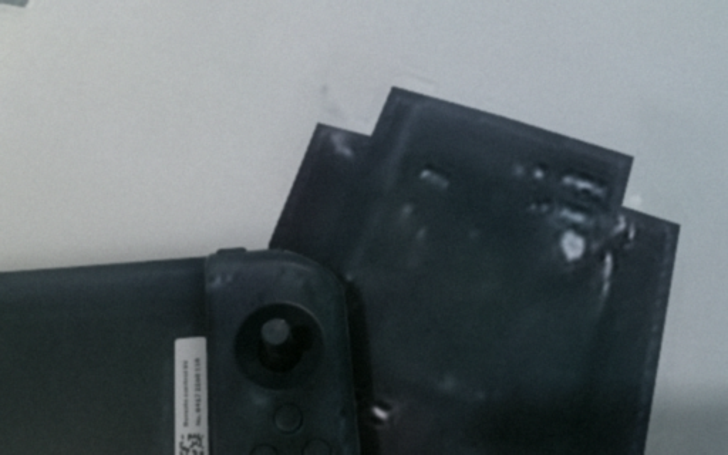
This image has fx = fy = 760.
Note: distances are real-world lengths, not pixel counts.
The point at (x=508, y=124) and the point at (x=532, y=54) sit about 4 cm from each other.
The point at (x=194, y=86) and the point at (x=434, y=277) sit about 13 cm from each other.
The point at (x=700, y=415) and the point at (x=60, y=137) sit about 26 cm from each other.
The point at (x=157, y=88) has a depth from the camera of 31 cm.
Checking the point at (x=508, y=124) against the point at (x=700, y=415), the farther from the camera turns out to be the point at (x=508, y=124).
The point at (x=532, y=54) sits 33 cm from the camera.
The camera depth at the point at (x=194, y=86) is 32 cm.
